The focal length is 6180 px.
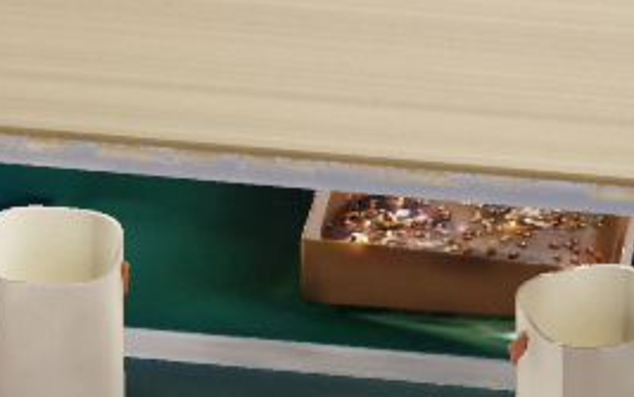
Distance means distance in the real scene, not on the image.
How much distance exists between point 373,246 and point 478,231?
3.51 inches

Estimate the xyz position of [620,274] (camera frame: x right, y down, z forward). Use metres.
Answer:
(0.217, 0.054, 4.407)

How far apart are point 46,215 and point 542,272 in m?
0.383

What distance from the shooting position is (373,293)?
4.614 meters

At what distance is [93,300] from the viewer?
172.98 inches

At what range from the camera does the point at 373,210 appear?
4.666m

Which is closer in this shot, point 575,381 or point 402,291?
point 575,381

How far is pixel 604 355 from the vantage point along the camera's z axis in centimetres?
431.8

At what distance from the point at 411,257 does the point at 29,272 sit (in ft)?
0.972

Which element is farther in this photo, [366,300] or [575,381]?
[366,300]

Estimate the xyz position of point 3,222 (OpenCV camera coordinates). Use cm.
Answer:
(-22.6, 1.7, 446.6)

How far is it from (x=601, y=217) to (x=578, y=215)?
1.8 centimetres

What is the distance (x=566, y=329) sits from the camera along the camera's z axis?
4.425 metres

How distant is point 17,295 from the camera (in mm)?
4388

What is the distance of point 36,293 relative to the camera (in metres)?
4.385

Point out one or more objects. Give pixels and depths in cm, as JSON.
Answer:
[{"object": "beige container", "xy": [62, 376], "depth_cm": 442.2}]

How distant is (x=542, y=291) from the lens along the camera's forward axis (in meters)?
4.399
